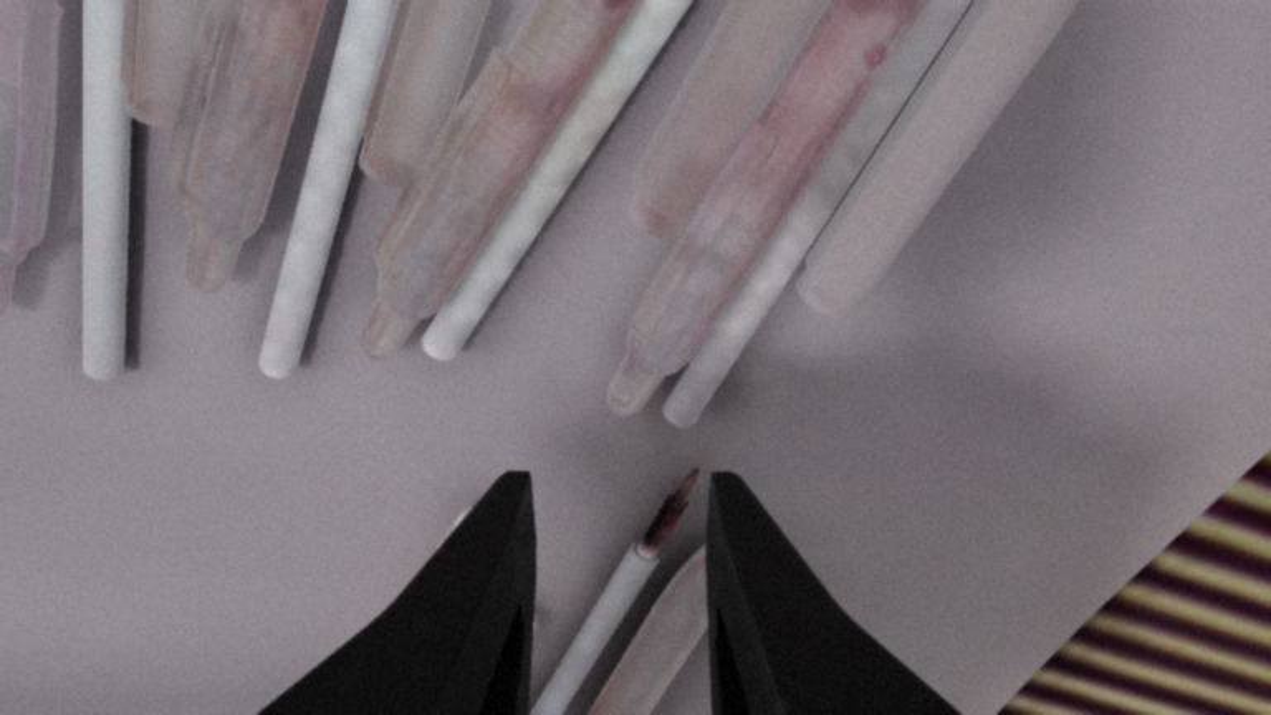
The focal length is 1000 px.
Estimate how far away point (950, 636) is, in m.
0.205
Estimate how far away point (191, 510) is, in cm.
18.6
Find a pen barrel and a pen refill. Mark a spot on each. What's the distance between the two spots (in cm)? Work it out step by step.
Pen barrel: at (995, 71), depth ~ 12.6 cm
Pen refill: at (98, 146), depth ~ 13.7 cm
Gap across the image ~ 11.9 cm
Depth gap = 13.7 - 12.6 = 1.1 cm
Total distance = sqrt(gap across the image**2 + depth gap**2) = sqrt(11.9**2 + 1.1**2) = 12.0 cm
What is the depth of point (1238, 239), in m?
0.152
